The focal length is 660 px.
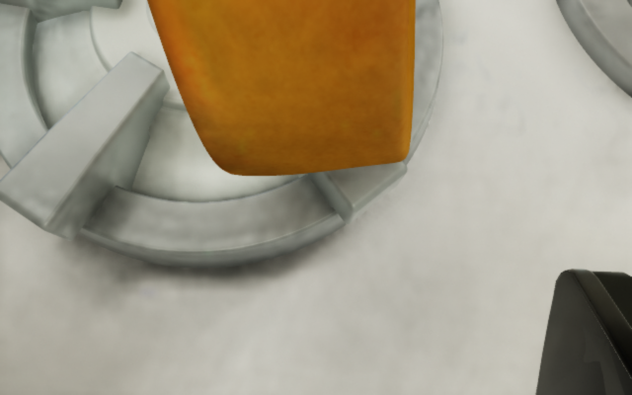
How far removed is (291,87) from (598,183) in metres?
0.121

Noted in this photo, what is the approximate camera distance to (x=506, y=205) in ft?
0.579

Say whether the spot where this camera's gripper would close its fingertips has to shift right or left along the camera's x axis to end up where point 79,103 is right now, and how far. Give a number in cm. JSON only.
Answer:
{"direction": "left", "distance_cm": 4.8}

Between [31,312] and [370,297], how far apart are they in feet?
0.279

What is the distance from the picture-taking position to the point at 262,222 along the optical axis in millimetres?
162

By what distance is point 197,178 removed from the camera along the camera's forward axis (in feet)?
0.565

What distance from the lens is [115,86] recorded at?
0.526 ft

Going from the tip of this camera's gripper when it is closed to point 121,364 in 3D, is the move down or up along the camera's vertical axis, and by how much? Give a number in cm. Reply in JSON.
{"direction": "down", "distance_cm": 2.7}

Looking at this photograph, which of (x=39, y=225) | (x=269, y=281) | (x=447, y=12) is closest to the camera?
(x=39, y=225)

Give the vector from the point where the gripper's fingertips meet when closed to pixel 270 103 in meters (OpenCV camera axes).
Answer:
(0.002, -0.026, 0.016)

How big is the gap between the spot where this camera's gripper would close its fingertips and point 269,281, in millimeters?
94

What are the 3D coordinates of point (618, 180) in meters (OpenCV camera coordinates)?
(0.082, -0.005, 0.179)

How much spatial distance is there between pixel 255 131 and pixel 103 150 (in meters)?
0.068

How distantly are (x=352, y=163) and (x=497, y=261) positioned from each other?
2.81 inches

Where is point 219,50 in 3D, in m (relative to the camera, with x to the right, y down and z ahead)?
(-0.012, -0.018, 0.083)

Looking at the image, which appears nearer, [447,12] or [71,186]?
[71,186]

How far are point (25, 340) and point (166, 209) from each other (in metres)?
0.047

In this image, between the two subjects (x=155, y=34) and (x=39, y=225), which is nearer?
(x=39, y=225)

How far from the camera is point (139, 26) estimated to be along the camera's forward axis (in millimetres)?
176

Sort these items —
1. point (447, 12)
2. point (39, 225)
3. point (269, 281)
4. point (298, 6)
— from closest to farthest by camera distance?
point (298, 6), point (39, 225), point (269, 281), point (447, 12)

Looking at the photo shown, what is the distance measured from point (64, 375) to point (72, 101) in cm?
7.1

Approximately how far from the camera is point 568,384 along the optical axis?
62mm

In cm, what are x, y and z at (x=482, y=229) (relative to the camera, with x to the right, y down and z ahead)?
(4.4, 0.8, 17.4)

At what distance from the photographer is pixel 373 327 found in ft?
0.540

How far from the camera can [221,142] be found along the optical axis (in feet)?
0.337

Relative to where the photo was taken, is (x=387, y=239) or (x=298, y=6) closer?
(x=298, y=6)

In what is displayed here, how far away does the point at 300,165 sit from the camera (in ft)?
0.377
